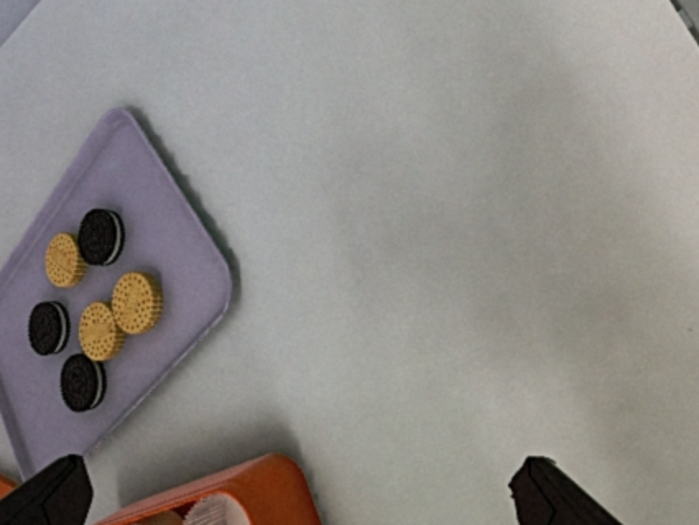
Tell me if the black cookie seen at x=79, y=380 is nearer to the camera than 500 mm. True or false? True.
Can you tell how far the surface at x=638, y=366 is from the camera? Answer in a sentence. The camera is separated from the surface at x=638, y=366 by 193 mm.
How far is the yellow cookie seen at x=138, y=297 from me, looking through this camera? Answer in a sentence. In this image, the depth of the yellow cookie seen at x=138, y=297 is roughly 321 mm.
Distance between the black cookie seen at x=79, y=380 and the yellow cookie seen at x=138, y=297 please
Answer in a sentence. The Euclidean distance from the black cookie seen at x=79, y=380 to the yellow cookie seen at x=138, y=297 measures 101 mm.
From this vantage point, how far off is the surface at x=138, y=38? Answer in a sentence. In camera coordinates, the surface at x=138, y=38 has a depth of 356 mm.
